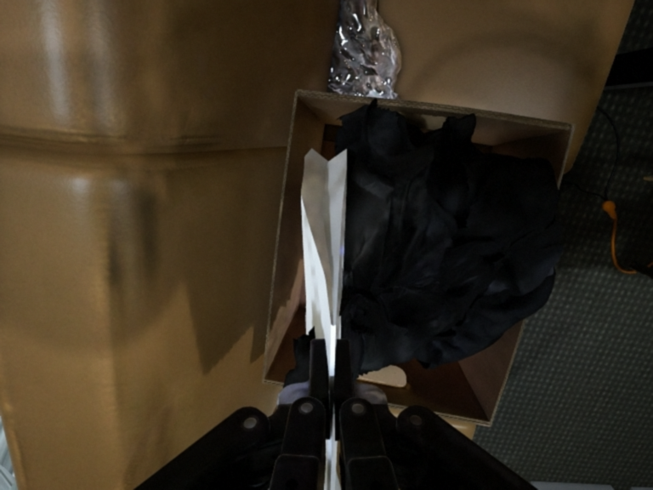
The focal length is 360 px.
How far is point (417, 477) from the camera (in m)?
0.115
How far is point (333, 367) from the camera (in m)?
0.130
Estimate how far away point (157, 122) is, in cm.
29.7
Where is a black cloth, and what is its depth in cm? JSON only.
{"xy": [490, 264], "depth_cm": 36.0}
